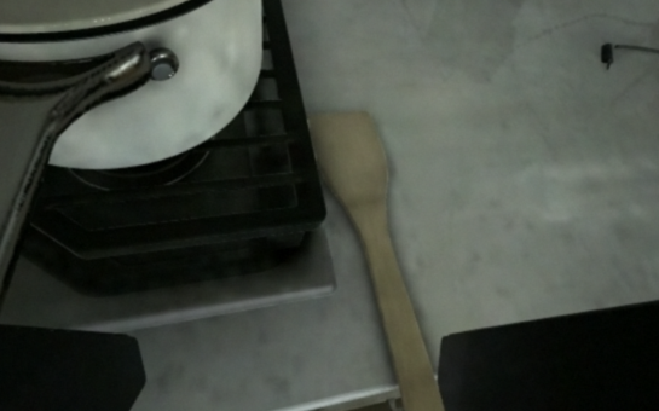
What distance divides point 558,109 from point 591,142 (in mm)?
48

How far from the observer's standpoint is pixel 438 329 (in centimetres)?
28.4

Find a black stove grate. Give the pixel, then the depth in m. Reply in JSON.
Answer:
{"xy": [185, 231], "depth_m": 0.250}

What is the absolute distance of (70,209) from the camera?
0.318 m

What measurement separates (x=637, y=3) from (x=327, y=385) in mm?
665

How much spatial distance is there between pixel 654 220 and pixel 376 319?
283 mm

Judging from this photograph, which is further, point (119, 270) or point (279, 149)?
point (279, 149)

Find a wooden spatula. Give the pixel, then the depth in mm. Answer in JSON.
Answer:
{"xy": [348, 144], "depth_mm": 354}

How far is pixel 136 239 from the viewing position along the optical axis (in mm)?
244

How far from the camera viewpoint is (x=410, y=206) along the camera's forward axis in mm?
334

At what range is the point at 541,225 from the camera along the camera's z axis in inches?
13.36

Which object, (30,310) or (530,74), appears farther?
(530,74)

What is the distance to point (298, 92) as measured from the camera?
320mm

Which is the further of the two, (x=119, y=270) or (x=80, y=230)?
(x=119, y=270)

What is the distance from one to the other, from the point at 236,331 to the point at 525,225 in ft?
0.812

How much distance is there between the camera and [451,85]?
41.6cm

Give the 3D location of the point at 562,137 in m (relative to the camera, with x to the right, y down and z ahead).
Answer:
(0.236, -0.069, 0.397)

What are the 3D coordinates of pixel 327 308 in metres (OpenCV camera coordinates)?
(-0.001, 0.072, 0.283)

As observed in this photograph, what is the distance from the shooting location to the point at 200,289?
0.892 feet
